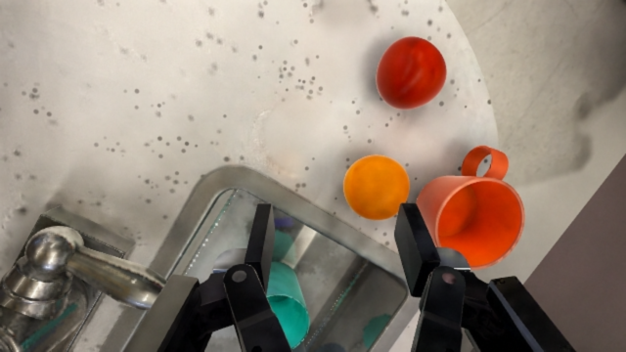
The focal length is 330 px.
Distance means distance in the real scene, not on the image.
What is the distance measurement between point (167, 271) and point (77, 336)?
65 mm

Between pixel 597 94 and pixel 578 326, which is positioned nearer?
pixel 597 94

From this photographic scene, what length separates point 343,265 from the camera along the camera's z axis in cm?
31.2

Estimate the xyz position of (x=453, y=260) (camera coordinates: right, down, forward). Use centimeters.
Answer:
(5.4, 3.2, 12.7)

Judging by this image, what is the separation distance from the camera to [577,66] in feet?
2.74

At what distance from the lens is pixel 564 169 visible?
34.95 inches

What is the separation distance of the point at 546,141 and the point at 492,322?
0.94m

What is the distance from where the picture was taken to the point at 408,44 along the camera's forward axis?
0.593 feet

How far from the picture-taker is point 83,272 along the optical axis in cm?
16.6

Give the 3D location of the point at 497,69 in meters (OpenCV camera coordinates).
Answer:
(0.451, -0.260, 0.810)

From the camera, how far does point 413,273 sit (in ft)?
0.44

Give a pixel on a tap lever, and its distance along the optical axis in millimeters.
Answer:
(45, 268), 160 millimeters

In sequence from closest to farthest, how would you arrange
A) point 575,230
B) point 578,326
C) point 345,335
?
point 345,335 < point 575,230 < point 578,326

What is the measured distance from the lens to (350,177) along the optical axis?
199 millimetres

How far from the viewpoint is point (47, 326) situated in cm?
16.7

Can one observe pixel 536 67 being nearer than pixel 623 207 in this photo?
Yes

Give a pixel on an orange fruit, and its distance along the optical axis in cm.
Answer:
[370,199], 19.2 cm

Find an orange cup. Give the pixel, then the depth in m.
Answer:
[484, 205], 0.230 m

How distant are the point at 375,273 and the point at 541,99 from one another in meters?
0.81

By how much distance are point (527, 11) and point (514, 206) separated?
817 mm
